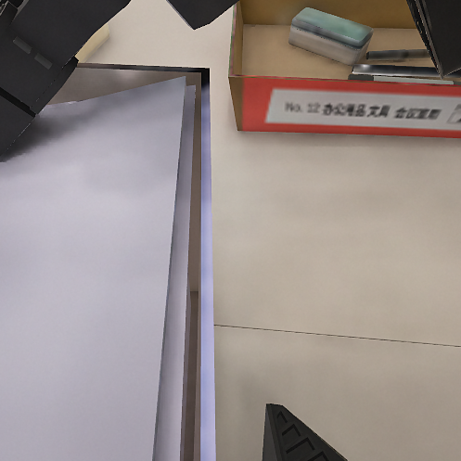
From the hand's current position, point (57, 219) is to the left.
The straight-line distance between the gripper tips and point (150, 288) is 4 centimetres.
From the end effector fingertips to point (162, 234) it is 6 centimetres.
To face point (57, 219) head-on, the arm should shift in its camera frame up.
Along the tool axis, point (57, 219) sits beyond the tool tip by 4 centimetres.
